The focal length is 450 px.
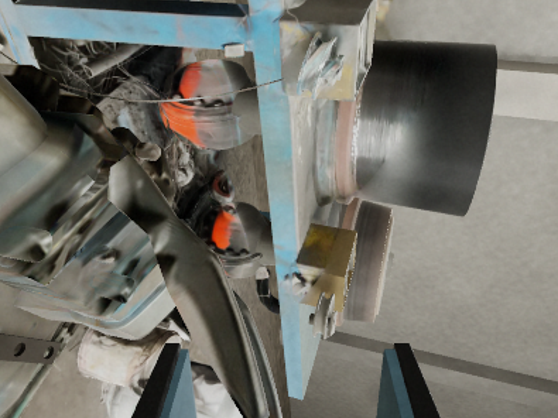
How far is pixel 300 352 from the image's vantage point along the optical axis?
1834mm

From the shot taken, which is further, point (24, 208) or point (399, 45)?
point (399, 45)

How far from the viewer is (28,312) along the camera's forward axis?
1.278ft

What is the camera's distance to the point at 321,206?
68.68 inches

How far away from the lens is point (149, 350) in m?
1.78

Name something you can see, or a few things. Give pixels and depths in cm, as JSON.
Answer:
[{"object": "dark perforated flat bar", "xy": [0, 346], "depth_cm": 36.4}]

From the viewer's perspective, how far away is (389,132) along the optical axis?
1404 millimetres

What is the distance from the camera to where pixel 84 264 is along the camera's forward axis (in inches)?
10.30

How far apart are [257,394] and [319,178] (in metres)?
1.39

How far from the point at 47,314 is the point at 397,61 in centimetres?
131.6

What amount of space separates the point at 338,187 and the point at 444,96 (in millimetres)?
447

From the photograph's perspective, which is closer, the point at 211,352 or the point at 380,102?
the point at 211,352

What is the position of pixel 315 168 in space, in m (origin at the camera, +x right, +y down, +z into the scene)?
(0.125, -0.135, 1.494)

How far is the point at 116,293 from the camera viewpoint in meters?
0.26

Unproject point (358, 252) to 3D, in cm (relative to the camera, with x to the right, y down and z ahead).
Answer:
(34.2, 18.1, 193.6)

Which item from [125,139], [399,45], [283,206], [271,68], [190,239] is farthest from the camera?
[399,45]

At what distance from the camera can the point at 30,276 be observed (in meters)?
0.22
